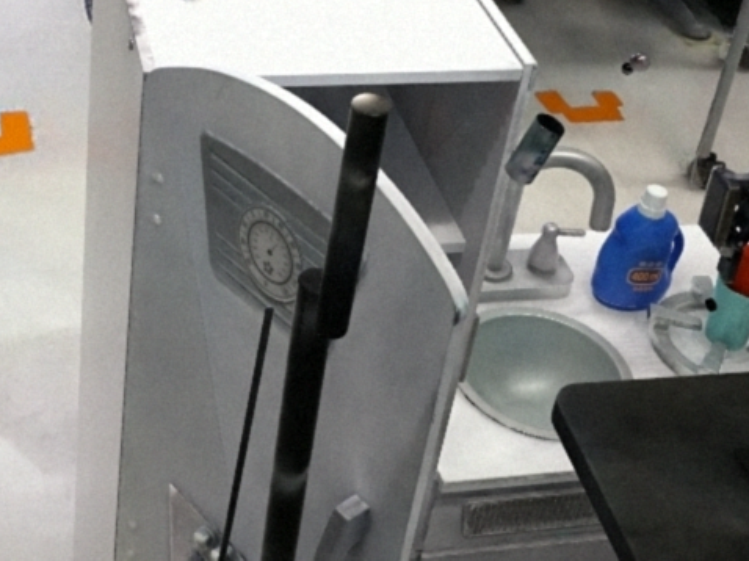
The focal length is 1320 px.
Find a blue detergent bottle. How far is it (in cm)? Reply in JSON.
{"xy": [627, 273], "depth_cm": 121.3}
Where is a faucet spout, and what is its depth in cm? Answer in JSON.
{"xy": [596, 217], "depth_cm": 118.8}
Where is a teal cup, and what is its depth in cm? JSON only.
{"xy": [741, 314], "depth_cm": 116.0}
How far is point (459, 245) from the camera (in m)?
0.960
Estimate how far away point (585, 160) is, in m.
1.162
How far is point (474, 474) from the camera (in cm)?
106.0
